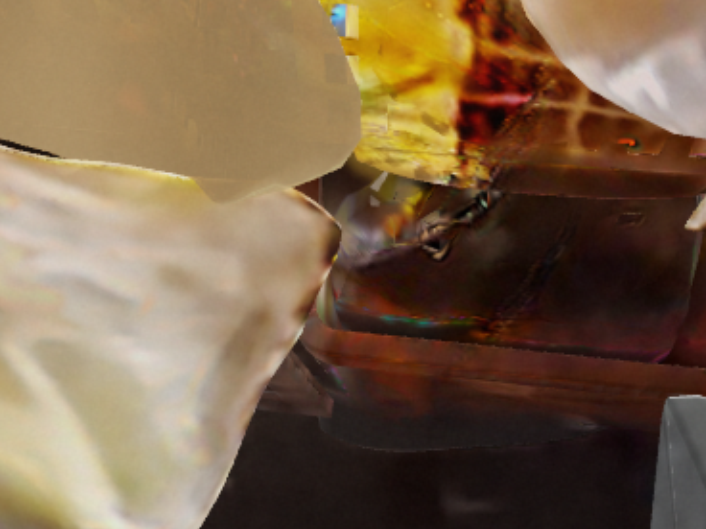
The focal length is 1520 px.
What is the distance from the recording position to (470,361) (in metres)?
0.85

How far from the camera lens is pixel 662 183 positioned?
0.67 metres

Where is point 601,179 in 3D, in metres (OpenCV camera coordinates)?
(0.111, -0.038, 0.672)

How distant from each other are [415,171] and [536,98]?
0.322 ft

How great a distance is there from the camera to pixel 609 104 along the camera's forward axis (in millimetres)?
608

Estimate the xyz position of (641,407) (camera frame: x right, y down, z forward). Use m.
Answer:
(0.192, 0.095, 1.001)

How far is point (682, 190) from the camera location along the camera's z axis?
68.0 centimetres

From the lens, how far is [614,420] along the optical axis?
1.08 meters

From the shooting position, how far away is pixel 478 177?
27.02 inches

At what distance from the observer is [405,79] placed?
0.62m

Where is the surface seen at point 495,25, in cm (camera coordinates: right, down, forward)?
(5.4, -9.0, 57.3)

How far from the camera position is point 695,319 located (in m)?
1.14

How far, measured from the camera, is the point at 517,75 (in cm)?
59.7
